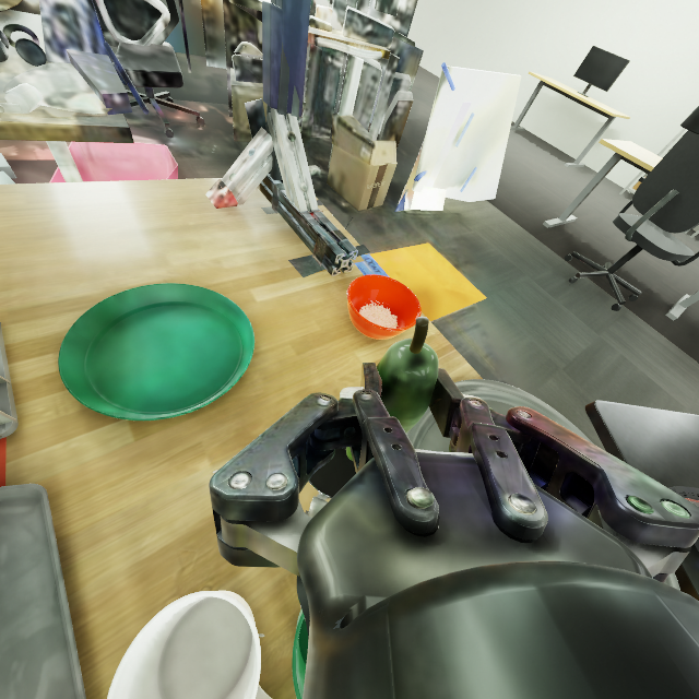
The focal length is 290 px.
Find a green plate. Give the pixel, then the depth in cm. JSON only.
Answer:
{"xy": [184, 326], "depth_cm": 36.5}

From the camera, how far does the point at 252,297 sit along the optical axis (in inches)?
16.70

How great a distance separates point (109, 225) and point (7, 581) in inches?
17.07

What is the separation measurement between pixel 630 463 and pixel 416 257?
177.6 cm

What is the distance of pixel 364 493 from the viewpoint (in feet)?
0.267

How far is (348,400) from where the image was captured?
0.134 metres

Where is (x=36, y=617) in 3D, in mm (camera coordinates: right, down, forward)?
(-205, 176, 192)

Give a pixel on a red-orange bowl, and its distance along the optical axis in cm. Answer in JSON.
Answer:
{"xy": [365, 288], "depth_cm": 44.9}

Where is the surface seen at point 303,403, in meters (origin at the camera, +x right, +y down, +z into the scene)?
(-0.019, 0.022, 0.117)

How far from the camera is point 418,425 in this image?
36.0 centimetres

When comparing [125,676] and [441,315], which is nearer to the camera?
[125,676]

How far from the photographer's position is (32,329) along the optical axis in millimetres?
318

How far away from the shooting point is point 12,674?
177 millimetres

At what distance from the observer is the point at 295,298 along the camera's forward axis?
444 mm

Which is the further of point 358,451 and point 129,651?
point 129,651

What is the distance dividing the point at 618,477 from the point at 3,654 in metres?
0.342

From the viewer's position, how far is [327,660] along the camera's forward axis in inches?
1.77

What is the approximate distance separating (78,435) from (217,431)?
0.120 metres

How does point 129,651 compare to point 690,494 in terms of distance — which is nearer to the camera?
point 129,651
